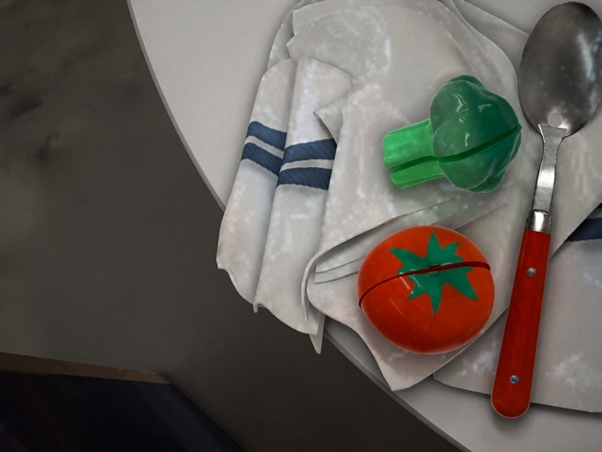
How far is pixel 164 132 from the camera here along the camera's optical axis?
1.286m

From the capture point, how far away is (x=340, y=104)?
16.67 inches

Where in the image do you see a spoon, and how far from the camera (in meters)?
(552,67), 0.412 meters

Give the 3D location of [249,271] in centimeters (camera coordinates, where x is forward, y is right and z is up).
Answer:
(41.1, -2.5, -2.2)

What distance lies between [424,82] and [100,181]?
3.110ft

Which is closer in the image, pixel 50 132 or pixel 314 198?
pixel 314 198

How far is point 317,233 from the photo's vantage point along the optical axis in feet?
1.361

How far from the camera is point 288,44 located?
0.440m

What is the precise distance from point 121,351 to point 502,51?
927 millimetres

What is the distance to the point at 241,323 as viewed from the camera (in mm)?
1202

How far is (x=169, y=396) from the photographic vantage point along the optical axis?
1115 millimetres

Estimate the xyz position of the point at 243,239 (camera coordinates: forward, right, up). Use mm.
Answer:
(414, -28, -7)

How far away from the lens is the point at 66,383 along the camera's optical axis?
84.1 centimetres

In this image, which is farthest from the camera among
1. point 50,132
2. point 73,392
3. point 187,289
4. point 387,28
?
point 50,132

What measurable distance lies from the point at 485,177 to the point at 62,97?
1.077m

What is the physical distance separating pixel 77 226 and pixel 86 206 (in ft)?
0.110

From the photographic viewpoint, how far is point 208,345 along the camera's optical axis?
3.950ft

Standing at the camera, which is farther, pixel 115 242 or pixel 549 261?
pixel 115 242
